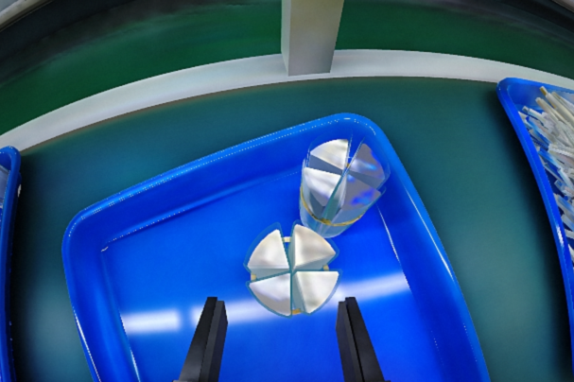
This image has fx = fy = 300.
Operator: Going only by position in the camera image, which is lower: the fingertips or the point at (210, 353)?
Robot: The point at (210, 353)
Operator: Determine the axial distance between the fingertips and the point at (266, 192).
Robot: 11.4 cm
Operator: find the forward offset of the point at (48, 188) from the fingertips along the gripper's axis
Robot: 12.3 cm
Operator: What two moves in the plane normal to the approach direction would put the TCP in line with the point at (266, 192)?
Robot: Left 1.1 cm, up 0.5 cm
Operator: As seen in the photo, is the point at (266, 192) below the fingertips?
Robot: No
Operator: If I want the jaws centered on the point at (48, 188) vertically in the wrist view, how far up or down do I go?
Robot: Up 1.3 cm
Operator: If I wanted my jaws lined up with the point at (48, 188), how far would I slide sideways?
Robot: Left 21.9 cm
